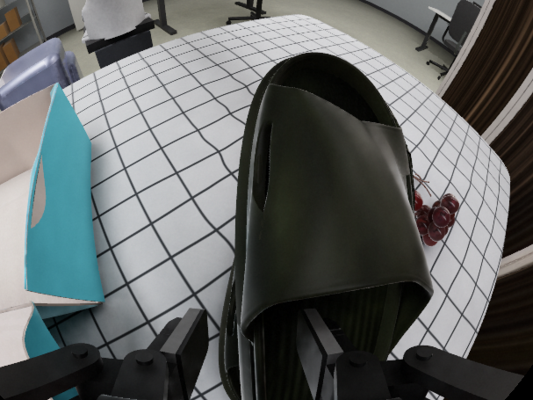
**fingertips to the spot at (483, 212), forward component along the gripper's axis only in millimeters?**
147 millimeters

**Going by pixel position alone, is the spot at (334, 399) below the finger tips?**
yes

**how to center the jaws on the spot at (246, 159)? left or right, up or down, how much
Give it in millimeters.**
left 4 millimeters; up 80 millimeters

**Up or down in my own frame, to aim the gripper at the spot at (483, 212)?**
up

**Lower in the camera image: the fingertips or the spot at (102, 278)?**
the fingertips

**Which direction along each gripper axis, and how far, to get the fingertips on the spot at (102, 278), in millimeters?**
left 135 millimeters; down 16 millimeters; forward 86 millimeters

